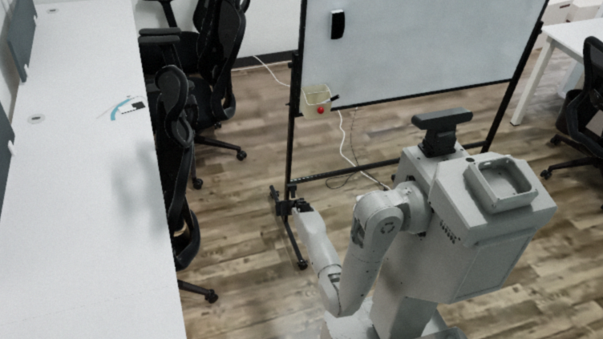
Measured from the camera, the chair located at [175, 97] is one hundred fifty-seven centimetres away.
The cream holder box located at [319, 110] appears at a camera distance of one hundred ninety-eight centimetres.
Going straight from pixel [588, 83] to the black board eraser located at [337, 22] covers one hundred eighty-two centimetres.
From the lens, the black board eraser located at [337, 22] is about one hundred eighty-one centimetres away.
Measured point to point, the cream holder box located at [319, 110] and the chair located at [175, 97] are sixty-five centimetres apart.
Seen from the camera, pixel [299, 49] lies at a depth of one hundred eighty-eight centimetres.
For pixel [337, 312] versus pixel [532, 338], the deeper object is pixel [532, 338].
